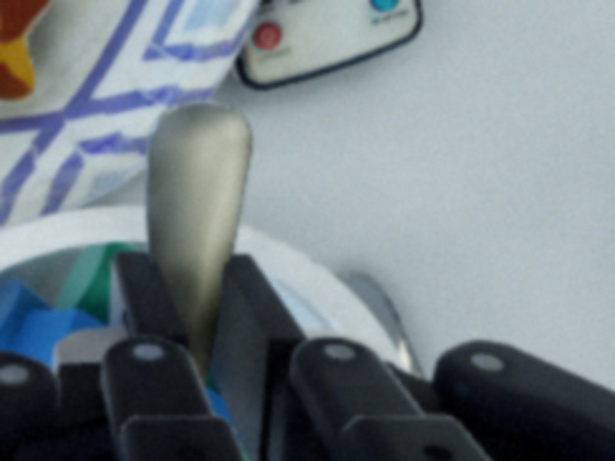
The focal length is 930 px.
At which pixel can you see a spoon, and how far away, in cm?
[215,172], 15.5 cm

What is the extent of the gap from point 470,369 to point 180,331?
0.125 ft

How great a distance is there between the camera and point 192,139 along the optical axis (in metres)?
0.151

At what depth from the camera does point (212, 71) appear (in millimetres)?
226

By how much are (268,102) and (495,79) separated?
0.066 metres

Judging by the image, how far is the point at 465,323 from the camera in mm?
321

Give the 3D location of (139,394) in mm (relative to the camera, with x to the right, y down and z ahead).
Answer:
(-20, 20, 113)

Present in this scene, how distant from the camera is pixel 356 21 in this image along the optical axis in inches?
9.87

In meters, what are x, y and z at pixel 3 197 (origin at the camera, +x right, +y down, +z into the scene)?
(-0.074, -0.008, 0.220)

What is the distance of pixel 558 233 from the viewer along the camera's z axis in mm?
318

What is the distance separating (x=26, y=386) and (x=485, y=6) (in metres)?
0.208

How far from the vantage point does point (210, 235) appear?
0.161m

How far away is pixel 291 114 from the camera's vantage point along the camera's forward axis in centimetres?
27.7

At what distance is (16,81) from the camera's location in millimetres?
228

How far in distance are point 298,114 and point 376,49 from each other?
0.032 m
